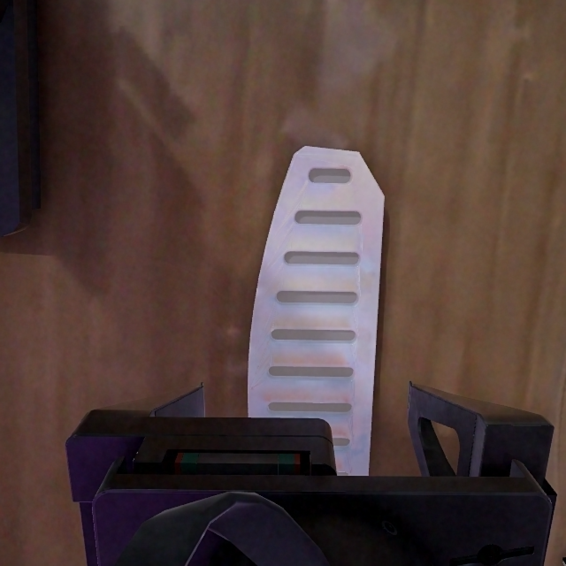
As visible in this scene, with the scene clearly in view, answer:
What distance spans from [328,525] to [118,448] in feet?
0.187

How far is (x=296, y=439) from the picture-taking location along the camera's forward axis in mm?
127

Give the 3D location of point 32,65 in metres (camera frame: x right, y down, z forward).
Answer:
(-0.106, -0.092, 0.218)

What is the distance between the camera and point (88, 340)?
25.0 cm

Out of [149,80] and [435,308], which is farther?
[435,308]

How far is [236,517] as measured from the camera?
66mm

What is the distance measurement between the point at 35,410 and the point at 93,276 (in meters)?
0.077

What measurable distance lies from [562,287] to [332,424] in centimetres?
12.7

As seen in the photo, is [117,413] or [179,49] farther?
[179,49]

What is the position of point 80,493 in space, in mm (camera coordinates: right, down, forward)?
(-53, 55, 134)

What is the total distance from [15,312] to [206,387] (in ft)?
0.323

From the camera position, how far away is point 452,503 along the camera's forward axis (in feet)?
0.366

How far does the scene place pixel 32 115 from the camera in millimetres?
222

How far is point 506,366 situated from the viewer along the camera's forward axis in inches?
9.98

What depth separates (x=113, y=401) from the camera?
25.7 cm

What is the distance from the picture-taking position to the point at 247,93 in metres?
0.226

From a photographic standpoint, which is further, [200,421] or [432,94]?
[432,94]
